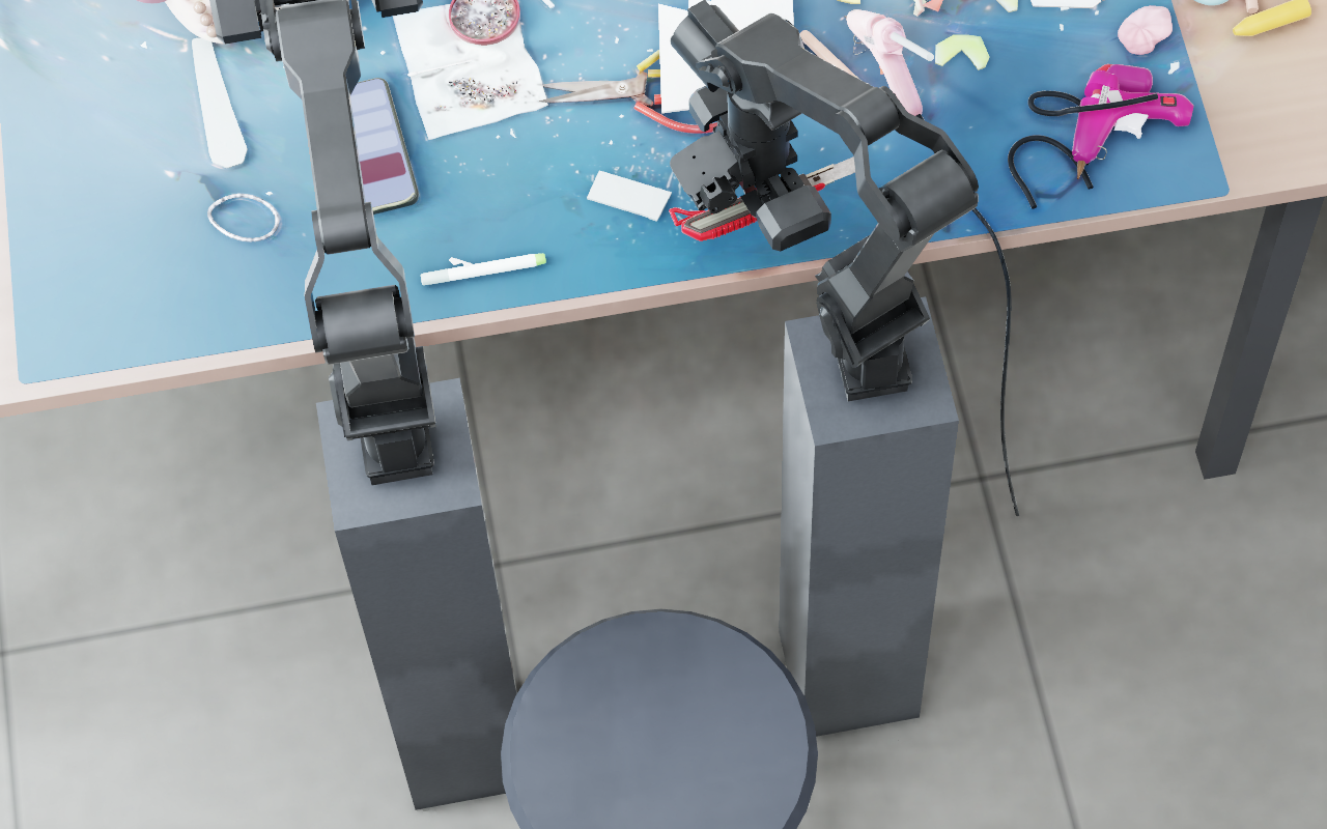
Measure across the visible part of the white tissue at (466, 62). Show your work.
True size ≈ 12.1 cm
Edges: (410, 78), (524, 47)
Size in the image = √((524 − 410)² + (78 − 47)²) = 118 px
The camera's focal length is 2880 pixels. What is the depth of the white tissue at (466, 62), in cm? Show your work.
Depth = focal length × true size ÷ size in the image = 2880 × 12.1 ÷ 118 = 295.3 cm
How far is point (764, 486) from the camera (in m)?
3.54
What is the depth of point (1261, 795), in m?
3.33
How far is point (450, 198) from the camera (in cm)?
287.4
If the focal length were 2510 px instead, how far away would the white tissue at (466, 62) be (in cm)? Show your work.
Depth = focal length × true size ÷ size in the image = 2510 × 12.1 ÷ 118 = 257.4 cm
